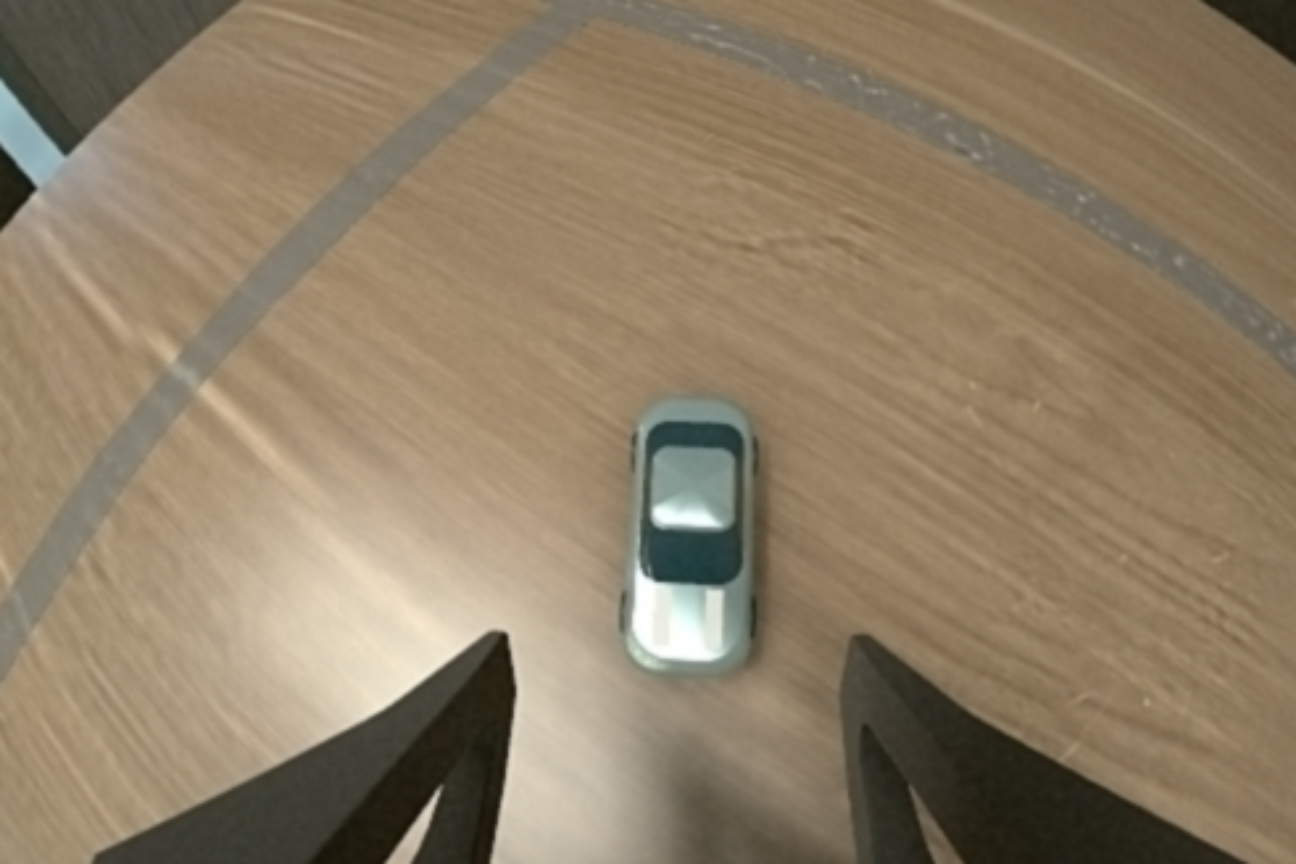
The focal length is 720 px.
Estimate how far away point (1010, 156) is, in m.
0.229
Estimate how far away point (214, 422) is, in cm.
20.8
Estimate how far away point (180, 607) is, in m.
0.185
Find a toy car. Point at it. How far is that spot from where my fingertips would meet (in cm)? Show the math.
Where the fingertips would meet: at (678, 664), depth ~ 11.4 cm
Toy car: at (659, 609), depth ~ 16.5 cm
Forward = object depth - fingertip depth = 16.5 - 11.4 = 5.1 cm
Right of the fingertips ~ -0.1 cm
Down from the fingertips ~ 0.2 cm
Total distance = sqrt(forward**2 + right**2 + down**2) = sqrt(5.1**2 + (-0.1)**2 + 0.2**2) = 5.1 cm
